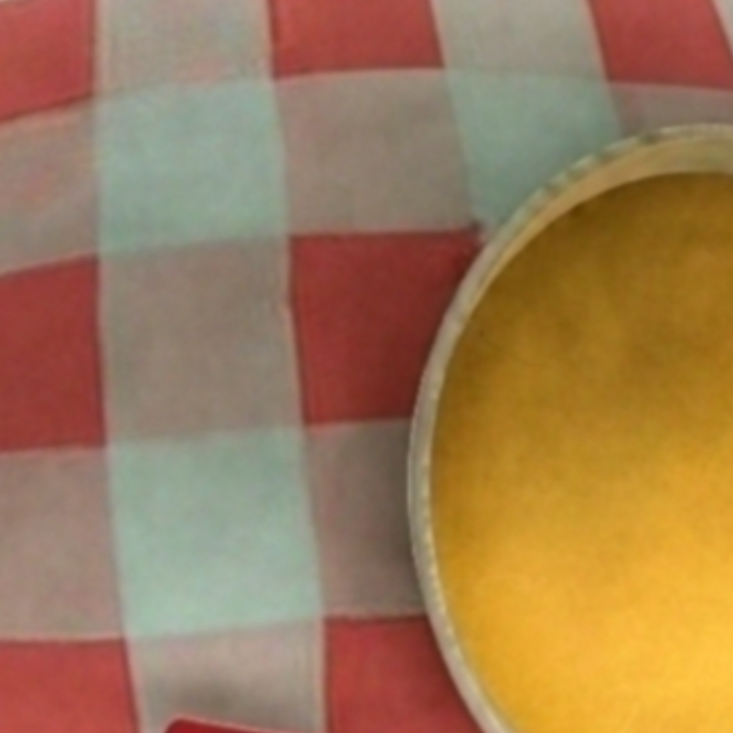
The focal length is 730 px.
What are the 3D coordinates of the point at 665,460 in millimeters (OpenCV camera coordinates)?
(48, 13, 109)

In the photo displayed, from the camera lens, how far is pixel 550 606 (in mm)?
104

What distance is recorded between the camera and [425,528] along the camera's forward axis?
9.3cm

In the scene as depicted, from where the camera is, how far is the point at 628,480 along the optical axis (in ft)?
0.354

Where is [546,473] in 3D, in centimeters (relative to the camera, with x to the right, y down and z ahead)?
(2.7, 1.6, 10.7)

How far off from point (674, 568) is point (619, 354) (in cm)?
3.5

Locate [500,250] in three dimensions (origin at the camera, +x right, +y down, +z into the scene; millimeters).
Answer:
(18, -16, 99)

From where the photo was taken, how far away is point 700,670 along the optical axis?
4.11 inches

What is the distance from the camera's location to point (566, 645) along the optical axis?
10.3 centimetres

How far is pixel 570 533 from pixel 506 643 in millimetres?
19

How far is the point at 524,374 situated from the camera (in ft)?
0.358

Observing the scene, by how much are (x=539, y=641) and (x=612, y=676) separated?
15 millimetres

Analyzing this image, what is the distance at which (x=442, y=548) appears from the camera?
105 millimetres

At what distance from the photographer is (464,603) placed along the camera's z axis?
10.4 cm

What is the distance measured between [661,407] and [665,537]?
2.1 cm

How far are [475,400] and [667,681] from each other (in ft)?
0.183

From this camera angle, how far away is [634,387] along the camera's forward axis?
110 millimetres
